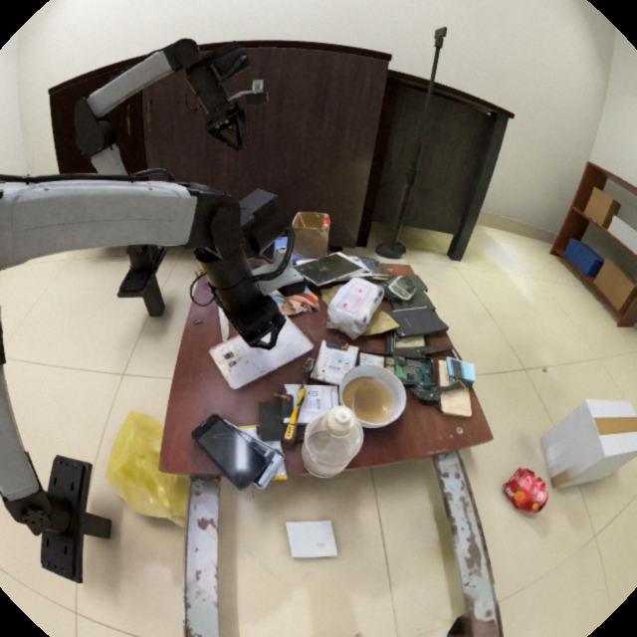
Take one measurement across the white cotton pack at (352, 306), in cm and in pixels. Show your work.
Physical span ≈ 8.5 cm
Endpoints: (333, 297), (371, 316)
Apparent span = √((371 − 333)² + (316 − 297)²) = 42 px
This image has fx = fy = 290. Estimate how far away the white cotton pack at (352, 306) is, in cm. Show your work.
Distance from the camera = focal length × physical span ÷ apparent span = 290 × 8.5 ÷ 42 = 58.7 cm
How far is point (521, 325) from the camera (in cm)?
93.6
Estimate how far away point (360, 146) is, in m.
0.741
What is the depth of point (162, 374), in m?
0.630
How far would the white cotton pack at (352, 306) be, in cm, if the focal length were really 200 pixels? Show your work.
Distance from the camera = focal length × physical span ÷ apparent span = 200 × 8.5 ÷ 42 = 40.5 cm
